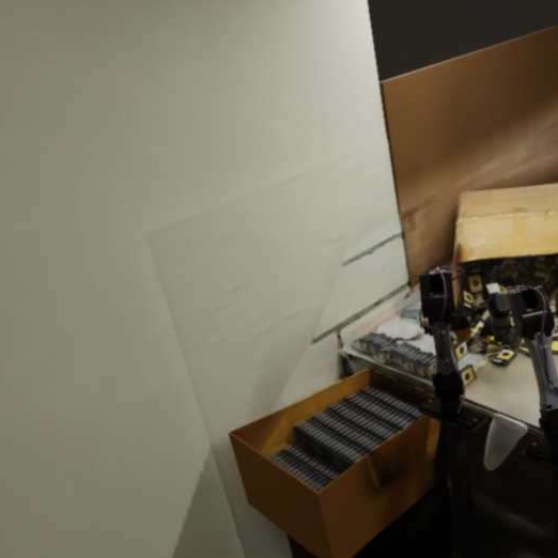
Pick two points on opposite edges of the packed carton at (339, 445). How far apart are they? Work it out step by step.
Physical size ≈ 51.3 cm
Edge pixels: (315, 392), (379, 532)
Size in the image = √((379 - 315)² + (532 - 392)²) = 154 px
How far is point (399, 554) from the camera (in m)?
2.37
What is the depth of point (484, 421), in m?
2.09
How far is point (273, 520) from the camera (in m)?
2.30
